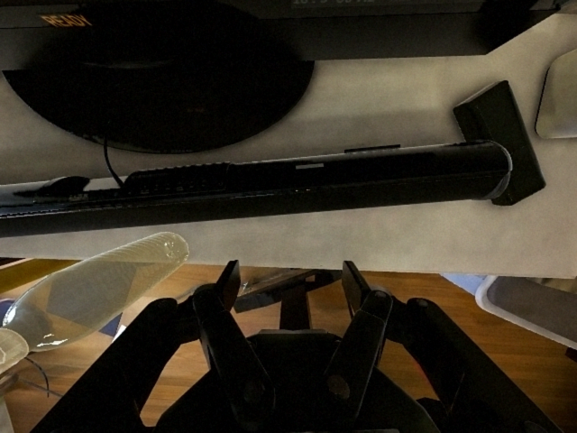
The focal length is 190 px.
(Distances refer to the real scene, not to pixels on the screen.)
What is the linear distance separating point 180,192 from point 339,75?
251 millimetres

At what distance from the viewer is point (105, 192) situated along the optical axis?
203mm

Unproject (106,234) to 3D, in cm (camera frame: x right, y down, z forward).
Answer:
(-29.5, 3.0, 30.4)

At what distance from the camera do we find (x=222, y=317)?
0.264 feet

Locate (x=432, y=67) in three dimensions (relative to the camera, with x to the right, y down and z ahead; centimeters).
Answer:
(19.0, -19.7, 24.7)

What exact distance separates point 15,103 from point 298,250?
0.460 metres

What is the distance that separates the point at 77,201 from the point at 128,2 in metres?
0.192

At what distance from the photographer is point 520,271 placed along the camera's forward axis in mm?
303

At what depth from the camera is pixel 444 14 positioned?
15.2 centimetres

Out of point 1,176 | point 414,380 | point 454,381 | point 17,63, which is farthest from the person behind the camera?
point 414,380

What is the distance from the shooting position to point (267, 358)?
7.0 centimetres

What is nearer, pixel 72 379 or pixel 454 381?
pixel 454 381

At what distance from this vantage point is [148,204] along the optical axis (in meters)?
0.203

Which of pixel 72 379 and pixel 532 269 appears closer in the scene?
pixel 532 269

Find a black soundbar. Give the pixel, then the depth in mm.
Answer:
[196, 187], 199 mm

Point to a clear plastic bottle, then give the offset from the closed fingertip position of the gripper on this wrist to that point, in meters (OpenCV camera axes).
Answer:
(72,300), offset (-0.171, 0.026, -0.010)

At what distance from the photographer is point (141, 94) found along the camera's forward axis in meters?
0.251

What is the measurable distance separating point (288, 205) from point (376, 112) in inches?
7.32

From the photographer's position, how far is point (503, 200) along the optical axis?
263 mm
